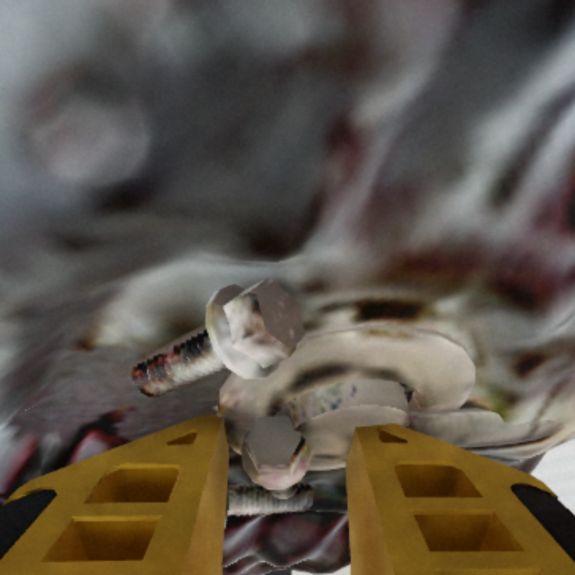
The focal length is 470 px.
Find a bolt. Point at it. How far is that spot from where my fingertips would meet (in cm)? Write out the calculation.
Where the fingertips would meet: at (288, 428), depth ≈ 9.6 cm
Bolt: at (269, 468), depth ≈ 8.2 cm
Ahead = object depth - fingertip depth = 8.2 - 9.6 = -1.4 cm
Right of the fingertips ≈ -0.3 cm
Down from the fingertips ≈ 0.4 cm
Distance = √(ahead² + right² + down²) = √((-1.4)² + (-0.3)² + 0.4²) = 1.5 cm
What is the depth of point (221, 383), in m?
0.085
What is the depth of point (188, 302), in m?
0.069
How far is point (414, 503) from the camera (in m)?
0.062
